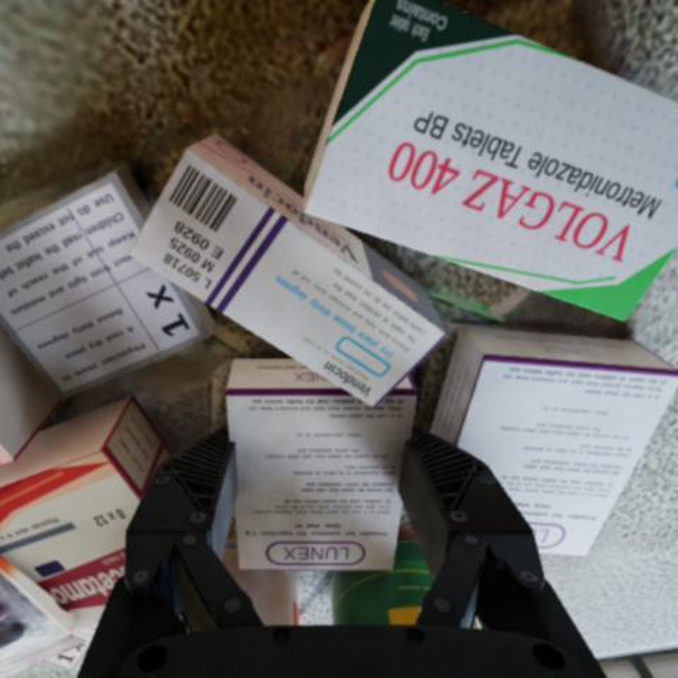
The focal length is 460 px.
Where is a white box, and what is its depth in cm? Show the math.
Pixel: (259, 274)
Endpoints: (164, 188), (426, 355)
Span in the image = sqrt((426 - 164)^2 + (355 - 188)^2) = 311 px
Physical span ≈ 9.5 cm
Distance = focal length * physical span / span in the image = 460 * 9.5 / 311 = 14.1 cm
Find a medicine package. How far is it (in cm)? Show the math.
Pixel: (60, 264)
Endpoints: (39, 210), (125, 372)
Span in the image = sqrt((125 - 39)^2 + (372 - 210)^2) = 183 px
Physical span ≈ 6.8 cm
Distance = focal length * physical span / span in the image = 460 * 6.8 / 183 = 17.1 cm
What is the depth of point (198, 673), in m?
0.077
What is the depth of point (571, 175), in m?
0.123
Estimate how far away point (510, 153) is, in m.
0.120
